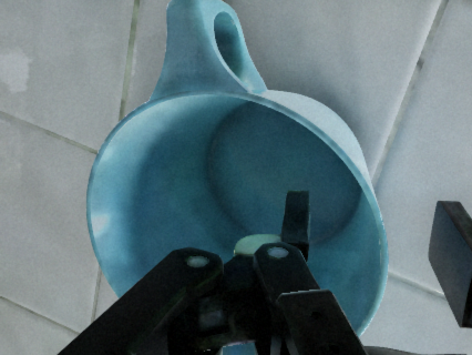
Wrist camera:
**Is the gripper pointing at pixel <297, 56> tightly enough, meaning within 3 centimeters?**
no

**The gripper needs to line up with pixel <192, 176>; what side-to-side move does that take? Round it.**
7 centimeters left

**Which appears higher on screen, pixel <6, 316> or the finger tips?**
the finger tips

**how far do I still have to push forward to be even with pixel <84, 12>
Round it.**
about 7 centimeters

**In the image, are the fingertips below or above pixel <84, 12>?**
below

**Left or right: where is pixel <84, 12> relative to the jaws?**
left

